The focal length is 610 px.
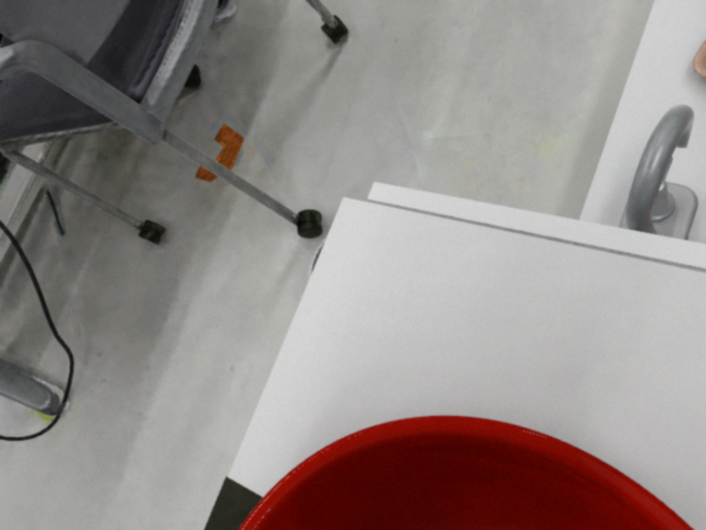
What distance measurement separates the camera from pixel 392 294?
0.802 ft

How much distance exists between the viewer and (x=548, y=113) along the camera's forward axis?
1.157m

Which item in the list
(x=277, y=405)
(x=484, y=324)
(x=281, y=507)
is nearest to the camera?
(x=281, y=507)

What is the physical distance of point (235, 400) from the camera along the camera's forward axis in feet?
4.099

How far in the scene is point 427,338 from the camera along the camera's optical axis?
23.2 cm

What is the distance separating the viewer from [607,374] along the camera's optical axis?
7.88 inches

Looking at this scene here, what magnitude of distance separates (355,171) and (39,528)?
1070 mm

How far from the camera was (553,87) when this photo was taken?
1.170 m

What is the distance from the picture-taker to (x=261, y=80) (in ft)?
5.049

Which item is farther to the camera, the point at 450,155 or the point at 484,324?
the point at 450,155

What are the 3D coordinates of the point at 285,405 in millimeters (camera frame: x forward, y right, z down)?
(249, -28, 58)

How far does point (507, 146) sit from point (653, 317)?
1.022m

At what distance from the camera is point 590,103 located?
1.126m

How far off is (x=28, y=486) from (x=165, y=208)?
0.730 m

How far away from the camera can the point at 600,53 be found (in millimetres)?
1151

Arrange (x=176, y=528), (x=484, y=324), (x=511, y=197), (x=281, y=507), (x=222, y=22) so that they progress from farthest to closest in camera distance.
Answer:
(x=222, y=22), (x=176, y=528), (x=511, y=197), (x=484, y=324), (x=281, y=507)

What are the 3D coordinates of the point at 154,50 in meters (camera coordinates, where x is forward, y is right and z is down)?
(0.996, -0.326, -0.353)

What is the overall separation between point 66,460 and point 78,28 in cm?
98.4

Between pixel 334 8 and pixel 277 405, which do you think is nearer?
pixel 277 405

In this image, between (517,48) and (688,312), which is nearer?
(688,312)

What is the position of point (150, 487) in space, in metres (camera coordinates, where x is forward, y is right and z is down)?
(1.271, -0.425, 0.466)

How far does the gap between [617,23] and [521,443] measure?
121.3 cm

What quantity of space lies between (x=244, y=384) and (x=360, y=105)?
2.176ft
